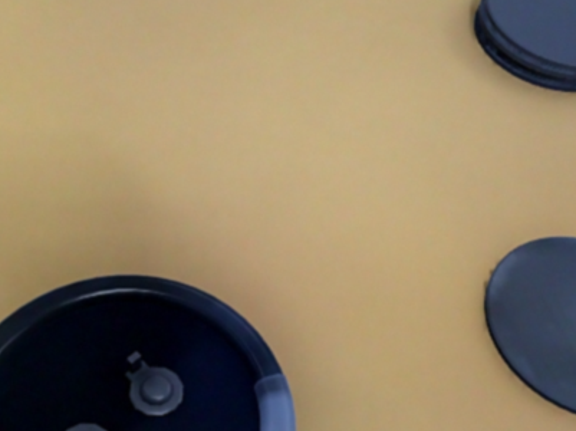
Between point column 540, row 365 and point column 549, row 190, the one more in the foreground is point column 540, row 365.
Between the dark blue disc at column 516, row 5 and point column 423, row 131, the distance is 4.6 centimetres.
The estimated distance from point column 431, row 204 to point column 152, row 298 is 9.3 centimetres.
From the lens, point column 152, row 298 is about 10.1 centimetres away.
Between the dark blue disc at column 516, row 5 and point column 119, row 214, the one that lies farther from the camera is the dark blue disc at column 516, row 5.
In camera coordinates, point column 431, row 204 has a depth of 18.1 centimetres.
